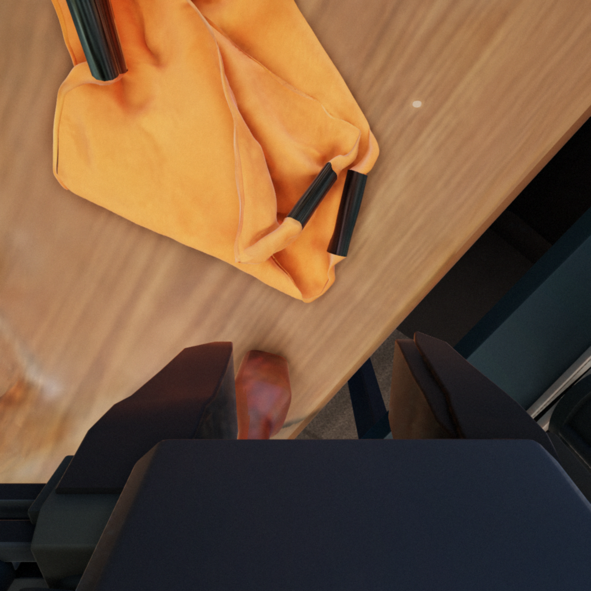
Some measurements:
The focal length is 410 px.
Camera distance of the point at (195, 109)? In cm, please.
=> Approx. 20.5 cm.
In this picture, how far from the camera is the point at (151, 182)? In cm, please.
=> Approx. 22.2 cm.
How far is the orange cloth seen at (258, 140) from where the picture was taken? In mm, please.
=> Approx. 213 mm.
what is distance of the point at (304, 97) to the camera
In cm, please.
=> Approx. 21.7 cm.
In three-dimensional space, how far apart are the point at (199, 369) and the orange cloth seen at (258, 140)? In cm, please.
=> Approx. 16.3 cm.
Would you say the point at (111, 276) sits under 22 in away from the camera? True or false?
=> True.
